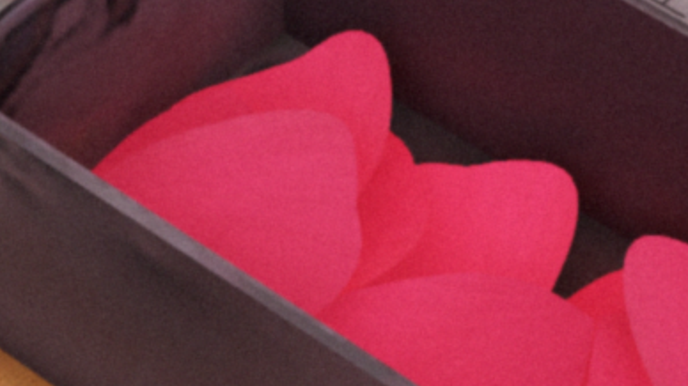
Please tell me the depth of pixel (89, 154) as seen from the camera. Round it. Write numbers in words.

Forty-one centimetres.

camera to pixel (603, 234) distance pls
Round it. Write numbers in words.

Forty-two centimetres.

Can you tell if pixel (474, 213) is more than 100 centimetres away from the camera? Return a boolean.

False

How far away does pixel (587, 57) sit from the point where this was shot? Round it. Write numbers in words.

Thirty-nine centimetres.

